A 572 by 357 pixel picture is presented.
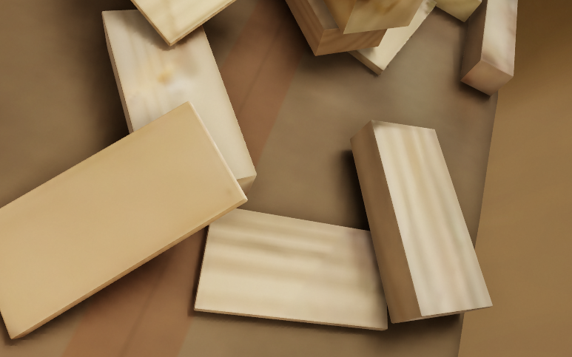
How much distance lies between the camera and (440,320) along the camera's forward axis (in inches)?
8.01

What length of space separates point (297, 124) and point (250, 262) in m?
0.09

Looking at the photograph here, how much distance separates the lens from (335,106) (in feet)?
0.80

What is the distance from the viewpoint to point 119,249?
155 mm

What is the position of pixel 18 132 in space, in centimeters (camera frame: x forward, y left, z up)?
(18.9, 11.9, 2.1)

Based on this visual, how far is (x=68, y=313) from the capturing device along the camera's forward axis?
16.5 cm

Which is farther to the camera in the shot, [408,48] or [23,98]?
[408,48]

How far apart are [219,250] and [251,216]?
0.070 ft

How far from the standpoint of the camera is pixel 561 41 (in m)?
0.26

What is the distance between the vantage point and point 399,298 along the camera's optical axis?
0.18 m

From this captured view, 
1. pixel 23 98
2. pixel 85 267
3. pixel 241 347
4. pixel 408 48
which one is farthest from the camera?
pixel 408 48

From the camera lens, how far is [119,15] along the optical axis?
0.647 ft

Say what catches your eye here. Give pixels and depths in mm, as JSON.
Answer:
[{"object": "wooden block", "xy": [407, 244], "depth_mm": 184}, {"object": "thin wooden board", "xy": [125, 222], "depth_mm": 157}]

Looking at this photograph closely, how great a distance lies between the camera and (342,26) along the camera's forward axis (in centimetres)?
22.7

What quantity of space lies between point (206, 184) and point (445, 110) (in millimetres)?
181

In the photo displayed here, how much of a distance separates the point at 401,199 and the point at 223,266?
8.8 centimetres

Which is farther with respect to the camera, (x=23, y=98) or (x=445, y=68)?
(x=445, y=68)

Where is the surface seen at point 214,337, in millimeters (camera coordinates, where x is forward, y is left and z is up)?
(175, 29, -66)
